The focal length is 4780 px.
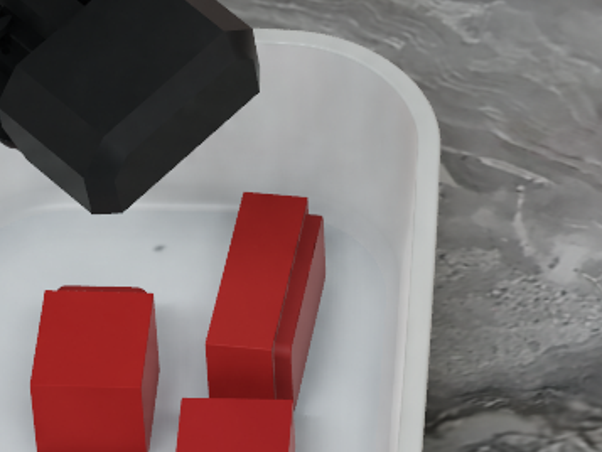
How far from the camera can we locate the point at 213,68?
123.8 cm

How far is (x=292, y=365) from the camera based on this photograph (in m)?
1.363

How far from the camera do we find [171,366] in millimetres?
1394

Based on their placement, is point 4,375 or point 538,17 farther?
point 538,17

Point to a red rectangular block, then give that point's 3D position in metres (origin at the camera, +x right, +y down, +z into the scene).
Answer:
(277, 265), at (-0.007, 0.011, 1.378)

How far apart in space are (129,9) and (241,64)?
0.108ft

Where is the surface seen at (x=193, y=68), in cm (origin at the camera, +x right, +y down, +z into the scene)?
(-2.8, -4.1, 123.6)

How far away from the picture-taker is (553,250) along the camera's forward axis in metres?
1.429

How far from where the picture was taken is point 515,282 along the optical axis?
1.419 metres

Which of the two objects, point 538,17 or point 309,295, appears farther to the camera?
point 538,17

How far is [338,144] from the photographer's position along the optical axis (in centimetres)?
141.7

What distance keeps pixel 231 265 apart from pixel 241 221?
0.73 inches

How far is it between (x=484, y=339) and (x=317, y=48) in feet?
0.324

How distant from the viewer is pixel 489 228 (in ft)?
4.712

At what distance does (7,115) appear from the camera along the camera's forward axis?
1.243 m

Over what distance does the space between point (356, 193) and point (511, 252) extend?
50mm

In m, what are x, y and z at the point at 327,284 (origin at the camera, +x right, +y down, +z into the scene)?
(0.008, 0.017, 1.418)

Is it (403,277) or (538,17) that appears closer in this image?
(403,277)
